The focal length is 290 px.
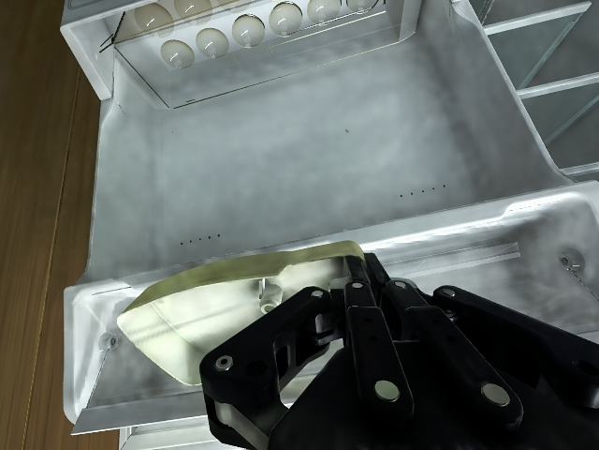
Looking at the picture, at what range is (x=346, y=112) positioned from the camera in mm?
396

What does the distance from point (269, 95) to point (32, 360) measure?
0.603 m

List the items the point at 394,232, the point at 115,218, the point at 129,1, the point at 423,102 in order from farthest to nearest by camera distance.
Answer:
the point at 423,102
the point at 115,218
the point at 129,1
the point at 394,232

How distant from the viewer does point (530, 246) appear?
0.891 ft

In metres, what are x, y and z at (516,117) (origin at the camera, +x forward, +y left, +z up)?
(0.269, -0.204, 0.101)

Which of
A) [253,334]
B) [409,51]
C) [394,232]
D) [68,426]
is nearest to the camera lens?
[253,334]

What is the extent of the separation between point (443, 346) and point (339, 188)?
290 mm

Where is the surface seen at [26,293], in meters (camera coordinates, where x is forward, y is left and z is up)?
(0.540, 0.517, -0.130)

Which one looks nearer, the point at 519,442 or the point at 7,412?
the point at 519,442

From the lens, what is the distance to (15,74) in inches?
30.12

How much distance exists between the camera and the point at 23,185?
63.1cm

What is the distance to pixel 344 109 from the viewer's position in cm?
39.8

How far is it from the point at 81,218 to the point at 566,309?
759 millimetres

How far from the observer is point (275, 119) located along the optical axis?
16.22 inches

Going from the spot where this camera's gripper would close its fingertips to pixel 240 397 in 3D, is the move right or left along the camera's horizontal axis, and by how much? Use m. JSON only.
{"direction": "left", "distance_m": 0.051}

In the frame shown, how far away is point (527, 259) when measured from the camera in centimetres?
27.9

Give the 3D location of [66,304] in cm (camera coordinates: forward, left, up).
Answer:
(25.0, 20.4, -6.9)

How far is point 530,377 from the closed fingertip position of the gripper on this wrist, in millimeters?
89

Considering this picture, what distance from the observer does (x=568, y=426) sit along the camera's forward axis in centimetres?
6.8

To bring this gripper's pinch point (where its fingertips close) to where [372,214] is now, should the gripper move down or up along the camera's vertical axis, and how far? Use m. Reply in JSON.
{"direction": "up", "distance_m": 0.038}

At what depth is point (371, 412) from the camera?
6.7 centimetres

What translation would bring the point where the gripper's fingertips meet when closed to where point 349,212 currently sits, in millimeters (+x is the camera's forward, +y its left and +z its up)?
(178, -27, 41)

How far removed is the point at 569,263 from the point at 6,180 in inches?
38.47

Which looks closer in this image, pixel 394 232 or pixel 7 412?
pixel 394 232

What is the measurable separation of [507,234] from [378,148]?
17.4cm

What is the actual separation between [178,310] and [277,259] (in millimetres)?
84
